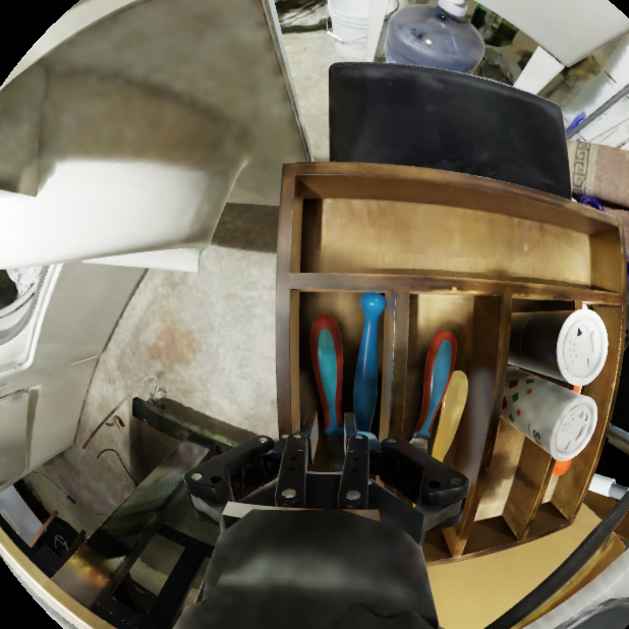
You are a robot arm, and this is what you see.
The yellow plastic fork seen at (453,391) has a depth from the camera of 19.1 cm.
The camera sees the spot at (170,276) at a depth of 93.2 cm.
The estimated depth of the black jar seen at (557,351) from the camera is 10.7 cm.
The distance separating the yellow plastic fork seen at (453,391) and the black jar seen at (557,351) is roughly 9.5 cm.
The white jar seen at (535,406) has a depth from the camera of 13.0 cm.
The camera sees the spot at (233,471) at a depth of 12.6 cm.
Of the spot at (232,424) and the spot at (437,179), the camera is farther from the spot at (232,424).
